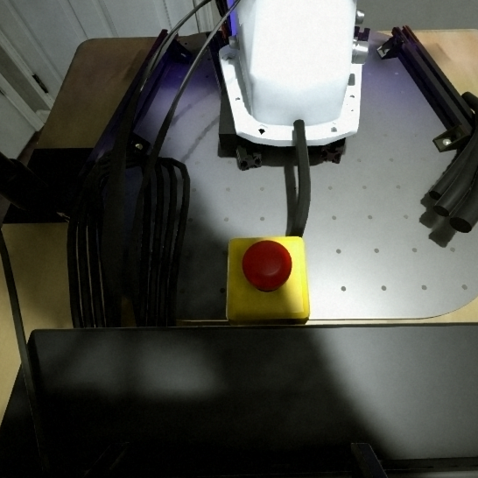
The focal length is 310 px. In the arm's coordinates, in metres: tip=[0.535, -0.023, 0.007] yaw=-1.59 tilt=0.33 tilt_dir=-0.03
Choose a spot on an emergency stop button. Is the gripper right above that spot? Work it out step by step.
Emergency stop button: pixel (277, 283)
Spot straight below the gripper: (248, 432)
Gap right in the image ≈ 0.019 m
Gap up in the image ≈ 0.090 m
Image right, in the arm's axes = (cos(yaw), sin(yaw)) = (cos(-1.59), sin(-1.59)) = (-0.019, -1.000)
Image up, in the arm's axes = (-sin(yaw), cos(yaw)) = (1.000, -0.019)
Move = gap right · image right + gap up · image up = 0.019 · (-0.019, -1.000) + 0.090 · (1.000, -0.019) = (0.090, -0.021) m
New position = tip + move = (0.535, -0.023) + (0.090, -0.021) = (0.625, -0.044) m
Length of the move = √(0.090² + (-0.021)²) = 0.092 m
Lined up (within 0.02 m)? 0.092 ≥ 0.02, so no
